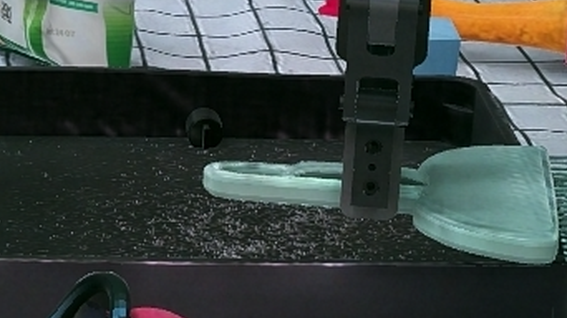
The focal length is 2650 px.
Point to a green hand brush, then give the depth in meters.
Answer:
(483,219), 0.976 meters

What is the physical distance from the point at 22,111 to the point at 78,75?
0.112 ft

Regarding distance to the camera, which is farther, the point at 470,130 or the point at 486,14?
the point at 486,14

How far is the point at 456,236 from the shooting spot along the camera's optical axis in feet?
3.190

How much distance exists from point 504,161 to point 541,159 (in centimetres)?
2.0

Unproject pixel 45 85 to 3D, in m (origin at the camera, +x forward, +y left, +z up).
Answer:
(1.336, 0.120, 0.037)

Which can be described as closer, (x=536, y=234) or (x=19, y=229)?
(x=536, y=234)

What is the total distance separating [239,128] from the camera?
135.4cm

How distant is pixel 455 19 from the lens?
1533 mm

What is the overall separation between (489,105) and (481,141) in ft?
0.069

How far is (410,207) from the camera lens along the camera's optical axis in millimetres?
1009

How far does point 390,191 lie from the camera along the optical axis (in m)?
1.001

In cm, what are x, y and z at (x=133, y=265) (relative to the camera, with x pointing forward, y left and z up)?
(108.5, 6.1, -4.4)

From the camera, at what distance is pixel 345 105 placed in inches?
37.96

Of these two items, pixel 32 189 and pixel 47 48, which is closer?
pixel 32 189

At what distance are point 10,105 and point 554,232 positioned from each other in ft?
1.447

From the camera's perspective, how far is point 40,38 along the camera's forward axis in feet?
4.757

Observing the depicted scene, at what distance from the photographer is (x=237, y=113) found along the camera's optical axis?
1351 mm
